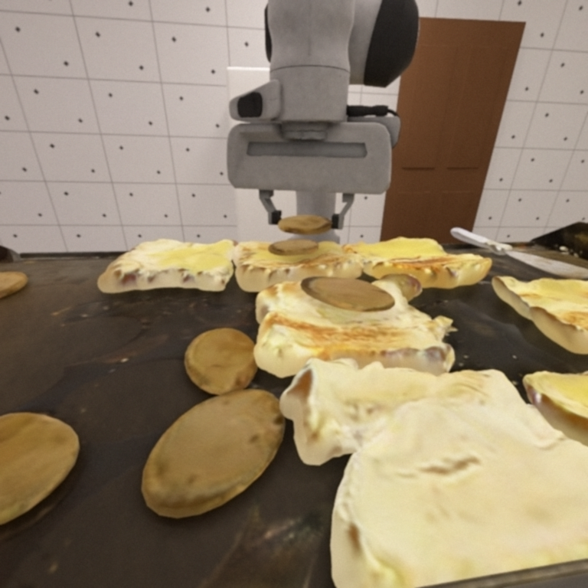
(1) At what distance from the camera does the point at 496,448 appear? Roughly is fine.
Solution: 7 in
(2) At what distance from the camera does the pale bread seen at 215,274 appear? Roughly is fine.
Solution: 16 in
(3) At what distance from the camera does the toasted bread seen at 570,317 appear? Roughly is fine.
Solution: 12 in
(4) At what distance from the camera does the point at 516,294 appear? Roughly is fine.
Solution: 14 in
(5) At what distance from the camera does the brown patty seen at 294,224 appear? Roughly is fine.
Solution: 15 in
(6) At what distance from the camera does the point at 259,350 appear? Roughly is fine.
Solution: 10 in
